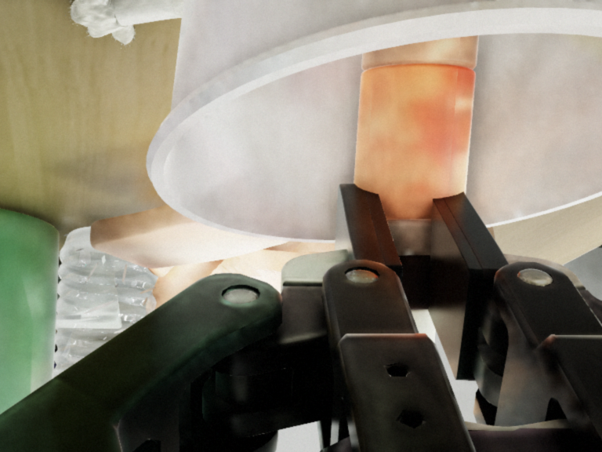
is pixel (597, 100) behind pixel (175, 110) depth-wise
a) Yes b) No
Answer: a) Yes
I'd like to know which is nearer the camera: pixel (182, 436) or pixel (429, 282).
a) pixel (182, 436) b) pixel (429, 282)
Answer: a) pixel (182, 436)
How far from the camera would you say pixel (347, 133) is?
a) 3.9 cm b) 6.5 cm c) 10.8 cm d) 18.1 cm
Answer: d) 18.1 cm
